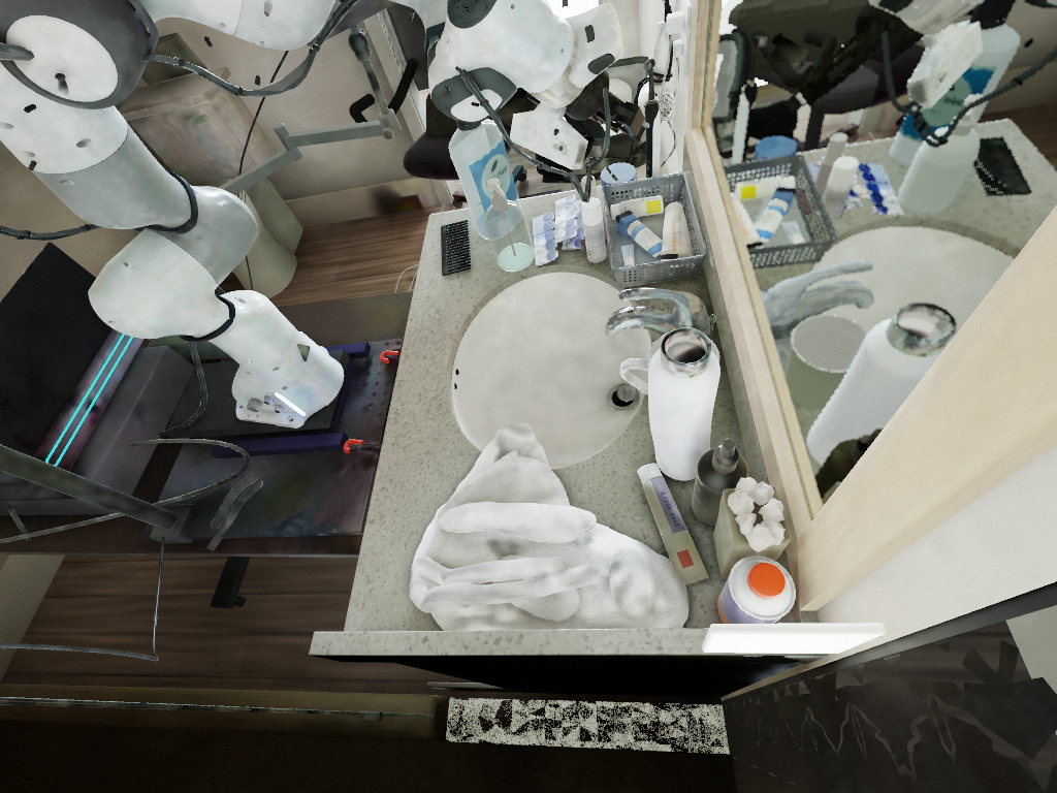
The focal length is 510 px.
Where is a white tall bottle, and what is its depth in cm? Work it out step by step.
Pixel: (696, 382)
Opposite edges: (648, 403), (714, 403)
Span in pixels = 714 - 648 = 66 px
Real span ≈ 7.0 cm
Distance = focal length × real span / span in pixels = 510 × 7.0 / 66 = 54.1 cm
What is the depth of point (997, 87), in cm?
21.8
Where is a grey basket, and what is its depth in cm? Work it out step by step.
Pixel: (648, 266)
Opposite edges: (606, 237), (698, 222)
Span in pixels = √((698 - 606)² + (237 - 222)²) = 93 px
Real span ≈ 15.7 cm
Distance = focal length × real span / span in pixels = 510 × 15.7 / 93 = 86.1 cm
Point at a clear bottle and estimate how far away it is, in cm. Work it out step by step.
Pixel: (515, 245)
Opposite edges: (491, 178), (521, 269)
Span in pixels = √((521 - 491)² + (269 - 178)²) = 96 px
Real span ≈ 17.4 cm
Distance = focal length × real span / span in pixels = 510 × 17.4 / 96 = 92.4 cm
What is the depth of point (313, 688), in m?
1.526
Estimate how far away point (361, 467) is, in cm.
93.3
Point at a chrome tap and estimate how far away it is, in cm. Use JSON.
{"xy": [695, 314], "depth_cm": 72.9}
